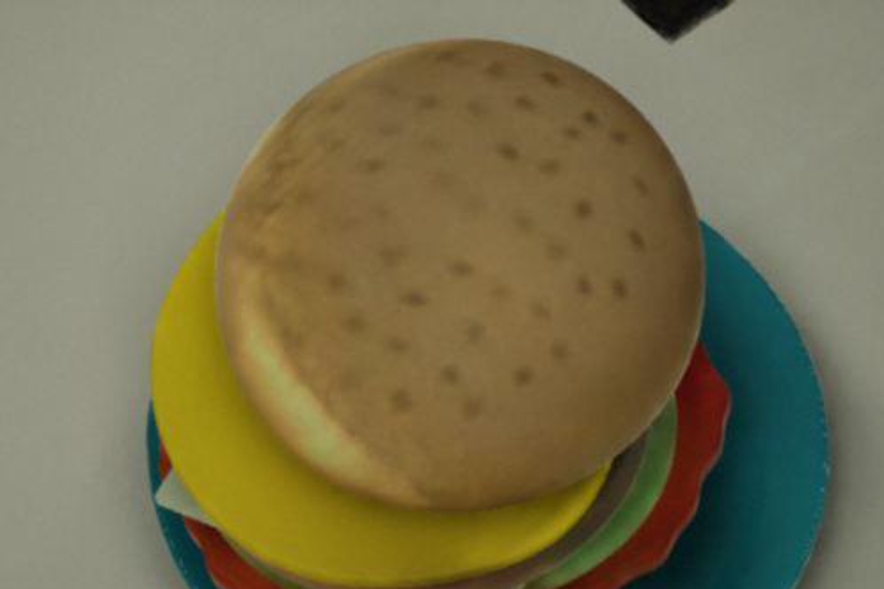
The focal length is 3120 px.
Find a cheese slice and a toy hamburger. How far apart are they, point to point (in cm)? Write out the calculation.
Cheese slice: pixel (229, 467), depth ~ 41.1 cm
Toy hamburger: pixel (506, 288), depth ~ 39.7 cm
Offset in the image plane ~ 4.3 cm
Depth offset = 41.1 - 39.7 = 1.4 cm
Distance = sqrt(offset in the image plane**2 + depth offset**2) = sqrt(4.3**2 + 1.4**2) = 4.5 cm
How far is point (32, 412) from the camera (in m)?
0.468
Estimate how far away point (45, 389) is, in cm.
47.0
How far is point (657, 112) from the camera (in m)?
0.500
